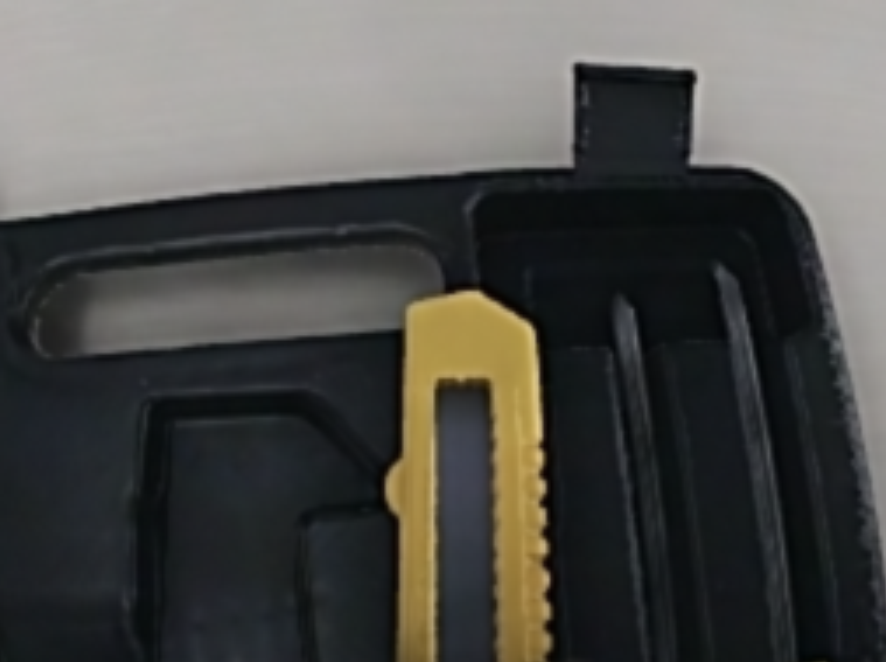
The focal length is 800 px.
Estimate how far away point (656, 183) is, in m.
0.17
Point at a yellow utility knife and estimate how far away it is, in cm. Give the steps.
Location: (495, 548)
Edge pixels: (400, 635), (548, 635)
Span in pixels = 548 - 400 = 148 px
Real span: about 2.2 cm
Depth = focal length * real span / span in pixels = 800 * 2.2 / 148 = 11.9 cm
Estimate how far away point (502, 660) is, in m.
0.12
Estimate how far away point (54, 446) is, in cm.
15.3
